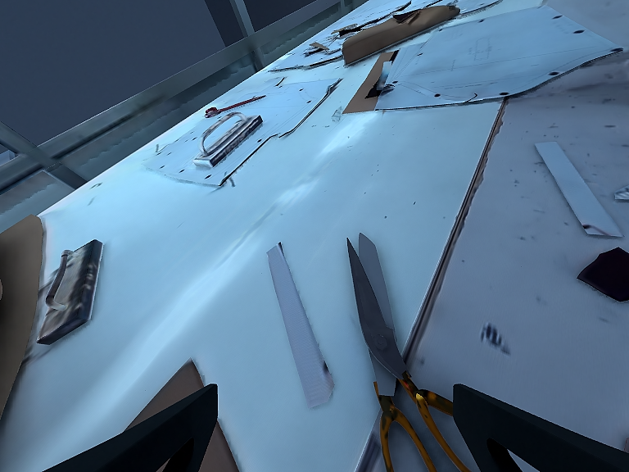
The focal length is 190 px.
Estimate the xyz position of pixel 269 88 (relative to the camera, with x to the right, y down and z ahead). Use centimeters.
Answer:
(-20.9, -67.7, 89.6)

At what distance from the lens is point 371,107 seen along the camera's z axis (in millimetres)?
536

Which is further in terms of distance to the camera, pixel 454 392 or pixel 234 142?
pixel 234 142

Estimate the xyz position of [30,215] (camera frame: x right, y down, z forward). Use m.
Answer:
(-1.038, -0.073, 0.712)

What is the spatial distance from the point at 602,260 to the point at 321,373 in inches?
12.43

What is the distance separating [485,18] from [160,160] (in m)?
1.297

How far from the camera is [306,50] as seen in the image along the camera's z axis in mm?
1079

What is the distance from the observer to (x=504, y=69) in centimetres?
47.1

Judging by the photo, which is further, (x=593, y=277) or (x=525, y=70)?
(x=525, y=70)

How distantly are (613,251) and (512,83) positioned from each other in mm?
437

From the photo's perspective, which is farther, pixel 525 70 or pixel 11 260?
pixel 11 260

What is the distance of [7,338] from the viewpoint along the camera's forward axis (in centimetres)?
35.7

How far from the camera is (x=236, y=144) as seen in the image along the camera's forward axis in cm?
60.4

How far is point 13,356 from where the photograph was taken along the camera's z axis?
1.071 feet

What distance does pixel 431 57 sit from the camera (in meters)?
0.630

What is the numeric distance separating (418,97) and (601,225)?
449 millimetres

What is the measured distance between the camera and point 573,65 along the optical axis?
41.0cm
